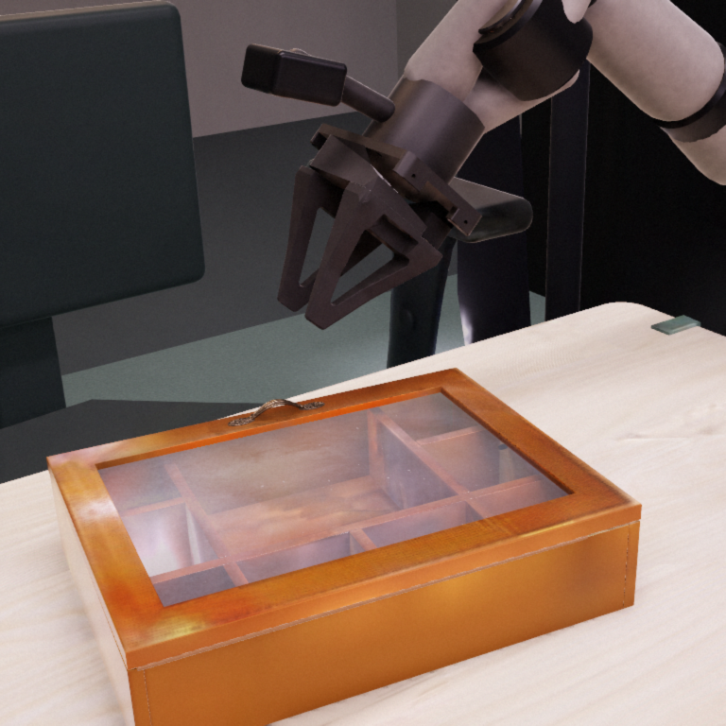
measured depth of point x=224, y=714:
496 mm
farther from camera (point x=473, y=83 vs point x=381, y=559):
point x=473, y=83
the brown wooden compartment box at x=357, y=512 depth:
566 mm
